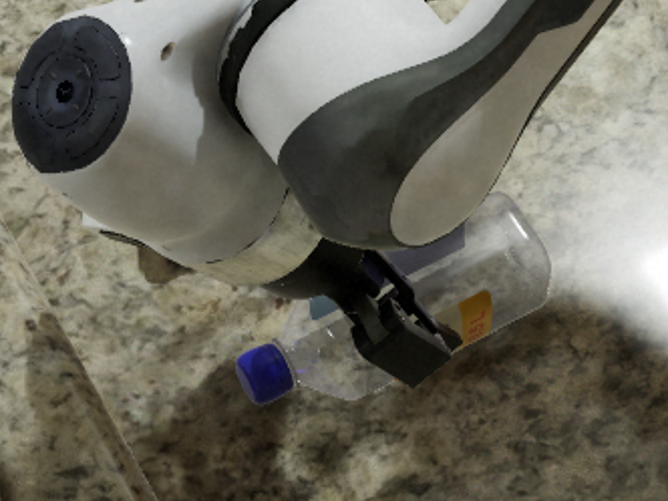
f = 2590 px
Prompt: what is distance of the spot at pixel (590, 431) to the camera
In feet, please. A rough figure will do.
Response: 5 feet

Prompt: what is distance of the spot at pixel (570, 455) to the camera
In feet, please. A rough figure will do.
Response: 5 feet

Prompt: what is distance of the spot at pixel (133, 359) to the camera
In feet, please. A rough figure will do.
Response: 5 feet

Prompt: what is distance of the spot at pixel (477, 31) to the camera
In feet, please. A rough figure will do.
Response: 4 feet

